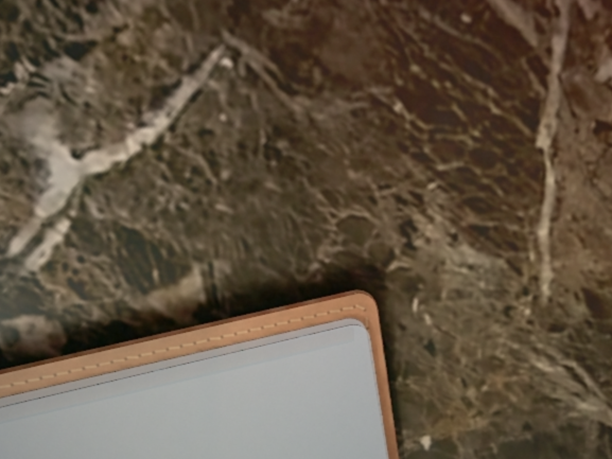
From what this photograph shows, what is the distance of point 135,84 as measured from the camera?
0.475 feet

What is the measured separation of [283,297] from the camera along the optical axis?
157 mm

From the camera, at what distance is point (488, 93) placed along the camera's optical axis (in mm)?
156

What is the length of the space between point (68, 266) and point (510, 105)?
4.61 inches

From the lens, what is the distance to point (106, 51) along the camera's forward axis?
143mm

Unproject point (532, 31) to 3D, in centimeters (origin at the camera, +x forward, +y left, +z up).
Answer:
(15.5, -5.7, 4.9)

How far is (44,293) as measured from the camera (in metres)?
0.149

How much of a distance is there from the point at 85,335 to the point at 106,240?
0.025 metres

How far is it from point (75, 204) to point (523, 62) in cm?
11.6

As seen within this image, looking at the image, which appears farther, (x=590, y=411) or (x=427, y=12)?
(x=590, y=411)

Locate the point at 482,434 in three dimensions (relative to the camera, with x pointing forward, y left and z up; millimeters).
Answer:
(170, -50, -58)

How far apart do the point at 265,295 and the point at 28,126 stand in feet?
0.224

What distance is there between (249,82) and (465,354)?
3.60 inches

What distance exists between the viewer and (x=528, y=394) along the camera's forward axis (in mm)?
170

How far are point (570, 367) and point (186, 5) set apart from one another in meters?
0.139

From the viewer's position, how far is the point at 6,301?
148 mm

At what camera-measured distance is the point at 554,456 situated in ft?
0.571

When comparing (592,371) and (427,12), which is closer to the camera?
(427,12)

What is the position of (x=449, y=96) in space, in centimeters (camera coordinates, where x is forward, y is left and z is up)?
(15.5, -3.6, 3.3)

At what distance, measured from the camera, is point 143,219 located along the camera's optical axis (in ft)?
0.491
